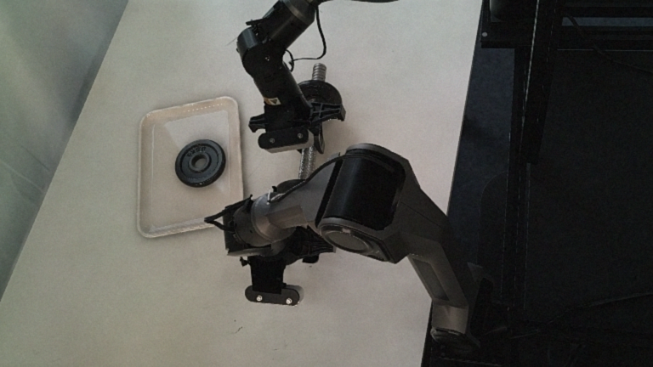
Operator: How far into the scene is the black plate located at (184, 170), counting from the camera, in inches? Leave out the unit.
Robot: 48.5
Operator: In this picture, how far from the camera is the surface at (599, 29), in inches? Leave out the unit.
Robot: 47.4
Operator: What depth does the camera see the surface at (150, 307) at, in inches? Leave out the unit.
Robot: 45.0
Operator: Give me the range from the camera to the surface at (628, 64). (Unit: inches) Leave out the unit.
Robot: 46.5
